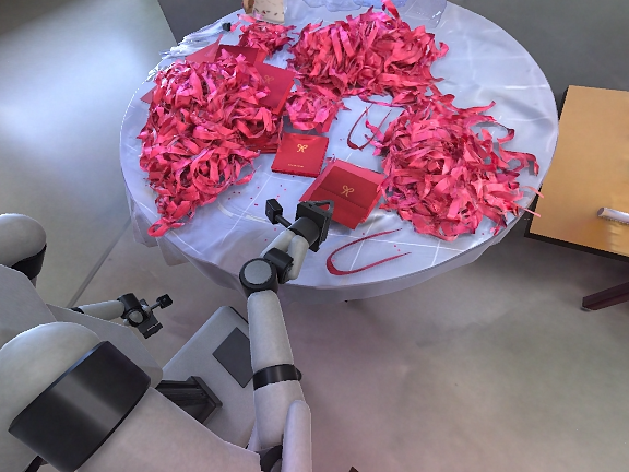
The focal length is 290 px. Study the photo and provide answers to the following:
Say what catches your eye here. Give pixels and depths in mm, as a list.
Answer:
- flat red packaging [343, 184]: 743 mm

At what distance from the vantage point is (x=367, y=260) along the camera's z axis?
0.697 metres

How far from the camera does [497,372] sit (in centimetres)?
131.8

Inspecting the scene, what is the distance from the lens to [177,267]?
5.319 ft

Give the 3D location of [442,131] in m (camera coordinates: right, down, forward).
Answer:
(0.326, -0.268, 0.768)

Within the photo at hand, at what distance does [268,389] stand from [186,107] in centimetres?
77.7

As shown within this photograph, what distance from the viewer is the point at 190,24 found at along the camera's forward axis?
1642 mm

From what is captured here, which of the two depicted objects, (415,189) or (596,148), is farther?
(596,148)

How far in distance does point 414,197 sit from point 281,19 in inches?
39.69

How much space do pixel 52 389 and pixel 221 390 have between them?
107.5 centimetres

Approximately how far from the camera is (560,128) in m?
1.280

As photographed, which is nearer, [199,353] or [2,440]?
[2,440]

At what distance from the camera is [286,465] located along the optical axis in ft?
1.004

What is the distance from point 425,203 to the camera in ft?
2.425

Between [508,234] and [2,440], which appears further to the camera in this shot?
[508,234]

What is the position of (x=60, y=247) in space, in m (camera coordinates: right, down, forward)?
(-1.637, 0.074, 1.724)

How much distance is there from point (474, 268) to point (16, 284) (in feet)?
5.568

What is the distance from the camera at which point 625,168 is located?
3.833 feet
